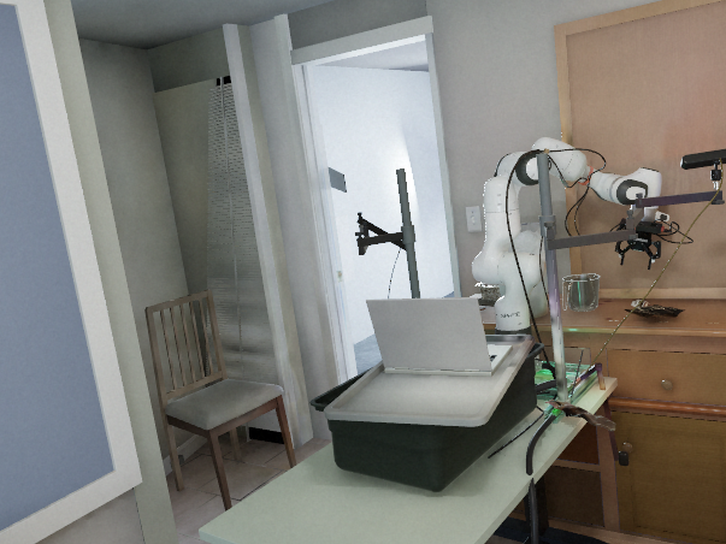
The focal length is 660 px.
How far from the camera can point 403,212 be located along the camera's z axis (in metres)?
2.077

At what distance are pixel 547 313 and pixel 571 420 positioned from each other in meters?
0.700

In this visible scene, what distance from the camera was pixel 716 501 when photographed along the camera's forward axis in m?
2.146

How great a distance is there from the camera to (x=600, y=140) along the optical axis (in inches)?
97.87

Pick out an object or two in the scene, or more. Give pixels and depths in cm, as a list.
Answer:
- chair [217, 411]: 310.9 cm
- cabinet [670, 380]: 213.1 cm
- laptop [419, 335]: 170.6 cm

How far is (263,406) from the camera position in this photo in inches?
129.07

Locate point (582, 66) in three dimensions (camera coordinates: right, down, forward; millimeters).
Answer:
(842, -788, 2487)

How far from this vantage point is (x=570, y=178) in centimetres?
212.5

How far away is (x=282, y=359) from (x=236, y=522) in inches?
81.54

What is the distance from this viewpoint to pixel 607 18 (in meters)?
2.406

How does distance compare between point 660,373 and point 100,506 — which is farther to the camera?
point 660,373

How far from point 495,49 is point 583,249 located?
904 millimetres

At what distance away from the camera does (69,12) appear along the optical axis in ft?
5.838

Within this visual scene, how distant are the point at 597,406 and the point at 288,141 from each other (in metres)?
2.159

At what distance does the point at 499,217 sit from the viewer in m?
2.062

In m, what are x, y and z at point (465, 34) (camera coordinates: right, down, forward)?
(0.434, -1.006, 2.762)

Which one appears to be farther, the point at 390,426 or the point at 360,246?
the point at 360,246
